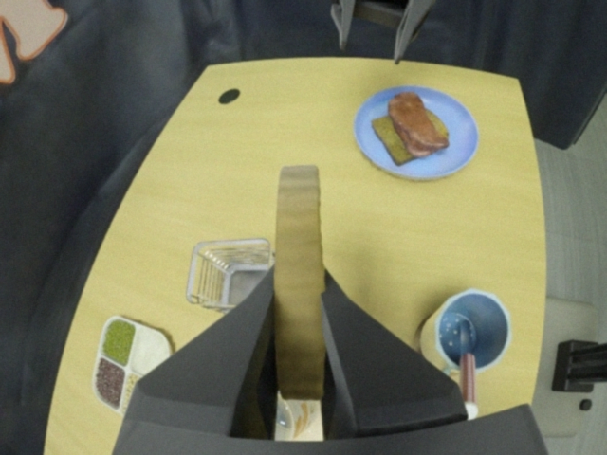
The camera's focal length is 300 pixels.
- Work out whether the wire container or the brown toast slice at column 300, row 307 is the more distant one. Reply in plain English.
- The wire container.
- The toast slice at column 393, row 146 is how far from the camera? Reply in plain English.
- The depth is 45.7cm.
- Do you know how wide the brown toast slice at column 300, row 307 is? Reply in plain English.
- About 1.4cm.
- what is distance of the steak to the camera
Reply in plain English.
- The steak sits about 45.2cm away.
